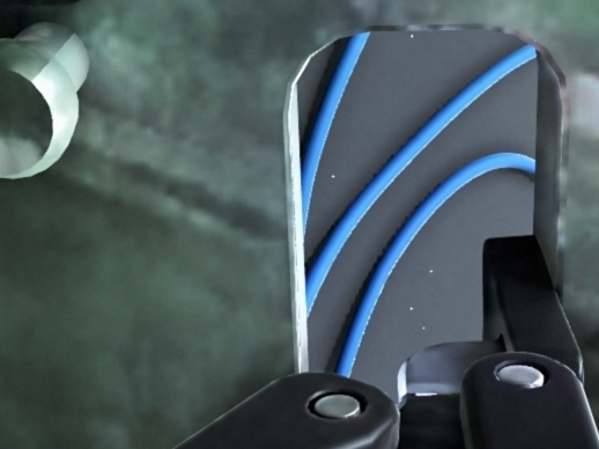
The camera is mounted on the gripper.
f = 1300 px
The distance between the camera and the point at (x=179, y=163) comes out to 5.7 inches.
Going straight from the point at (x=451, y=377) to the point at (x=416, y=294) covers 16.1 inches.
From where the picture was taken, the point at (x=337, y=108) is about 18.7 inches away.
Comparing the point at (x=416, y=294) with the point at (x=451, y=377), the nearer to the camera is the point at (x=451, y=377).
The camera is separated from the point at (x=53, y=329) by 6.1 inches.
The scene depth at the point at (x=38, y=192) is 5.8 inches.
